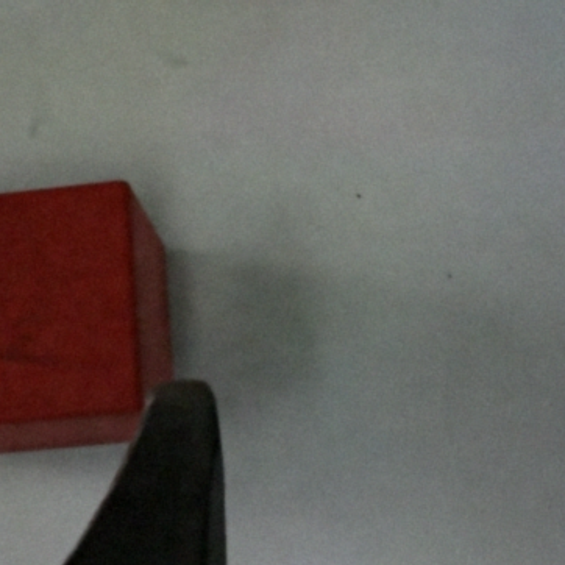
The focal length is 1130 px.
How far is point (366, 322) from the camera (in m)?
0.274
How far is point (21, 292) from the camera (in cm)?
23.3
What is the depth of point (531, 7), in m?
0.288
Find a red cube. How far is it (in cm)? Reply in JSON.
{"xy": [39, 339], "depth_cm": 23.0}
